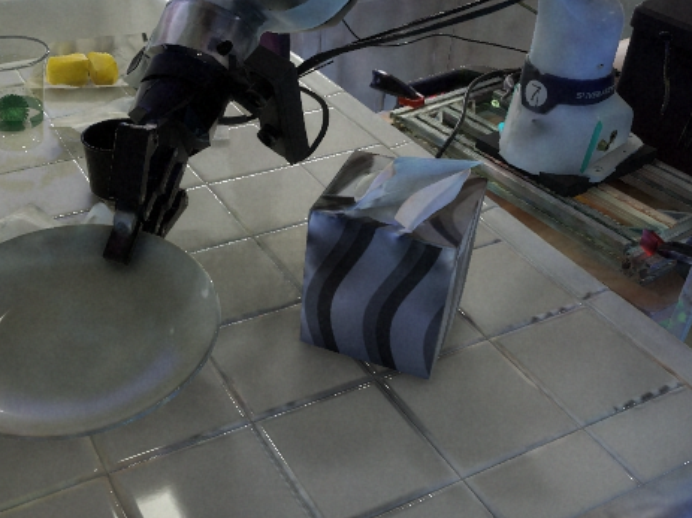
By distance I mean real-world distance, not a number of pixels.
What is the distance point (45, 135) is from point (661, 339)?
69.2cm

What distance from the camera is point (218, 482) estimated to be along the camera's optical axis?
0.567 m

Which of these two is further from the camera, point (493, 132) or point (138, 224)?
point (493, 132)

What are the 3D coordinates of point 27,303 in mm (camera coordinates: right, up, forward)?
(-244, -34, 620)

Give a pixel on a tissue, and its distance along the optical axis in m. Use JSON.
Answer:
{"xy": [435, 188], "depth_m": 0.587}

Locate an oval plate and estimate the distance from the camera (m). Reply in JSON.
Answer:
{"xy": [36, 373], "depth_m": 0.567}

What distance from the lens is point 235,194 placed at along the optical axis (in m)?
0.879

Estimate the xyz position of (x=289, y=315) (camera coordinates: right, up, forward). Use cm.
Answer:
(-4.9, -4.9, 72.2)

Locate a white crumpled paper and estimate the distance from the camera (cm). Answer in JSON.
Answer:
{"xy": [9, 227], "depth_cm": 76.0}

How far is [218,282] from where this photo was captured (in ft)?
2.466

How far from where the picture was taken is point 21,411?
533 mm

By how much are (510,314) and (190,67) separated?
0.347m

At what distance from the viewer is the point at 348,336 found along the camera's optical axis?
0.672 meters

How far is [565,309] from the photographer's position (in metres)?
0.762

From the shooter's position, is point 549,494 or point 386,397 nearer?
point 549,494

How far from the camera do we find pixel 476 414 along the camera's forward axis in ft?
2.112

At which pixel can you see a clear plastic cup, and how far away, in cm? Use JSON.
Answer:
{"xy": [8, 109], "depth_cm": 87.4}

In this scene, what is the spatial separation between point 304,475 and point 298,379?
3.79 inches

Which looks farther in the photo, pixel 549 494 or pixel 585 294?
pixel 585 294

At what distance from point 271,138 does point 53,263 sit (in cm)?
21.2

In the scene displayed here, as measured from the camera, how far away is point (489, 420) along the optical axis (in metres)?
0.640
